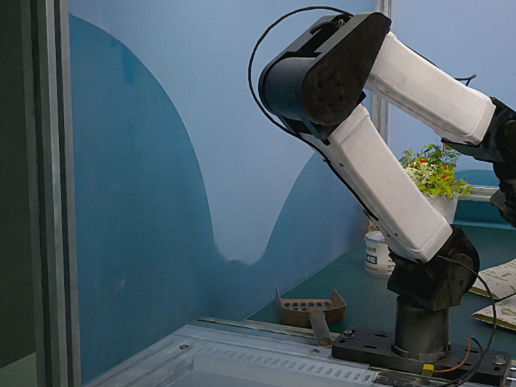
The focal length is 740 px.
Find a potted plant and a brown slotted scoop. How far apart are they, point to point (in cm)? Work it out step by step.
Potted plant: pixel (432, 175), depth ≈ 132.7 cm
Brown slotted scoop: pixel (286, 314), depth ≈ 98.0 cm
Offset in the image plane ≈ 30.2 cm
Depth offset = 132.7 - 98.0 = 34.7 cm
Distance = sqrt(offset in the image plane^2 + depth offset^2) = sqrt(30.2^2 + 34.7^2) = 46.0 cm
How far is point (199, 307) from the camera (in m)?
1.02
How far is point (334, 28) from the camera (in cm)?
75.2
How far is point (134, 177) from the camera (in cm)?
84.7
